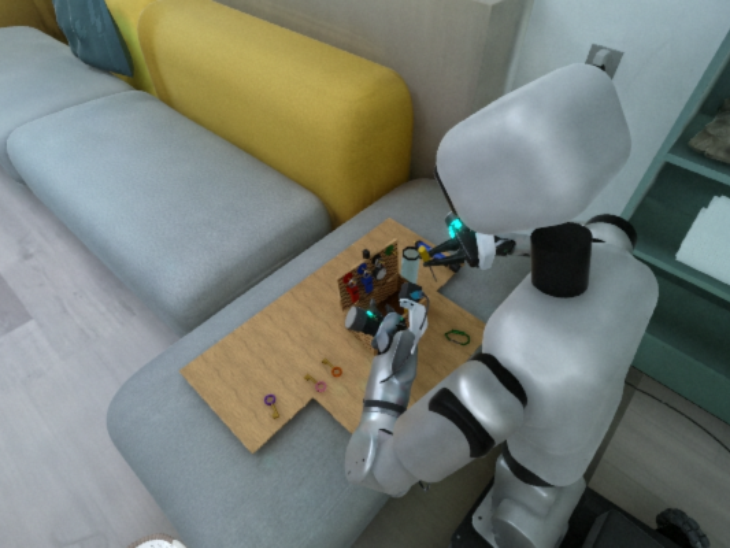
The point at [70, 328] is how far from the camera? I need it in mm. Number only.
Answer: 1440
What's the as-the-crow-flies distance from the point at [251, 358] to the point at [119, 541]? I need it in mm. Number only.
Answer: 583
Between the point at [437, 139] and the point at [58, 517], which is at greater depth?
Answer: point at [437, 139]
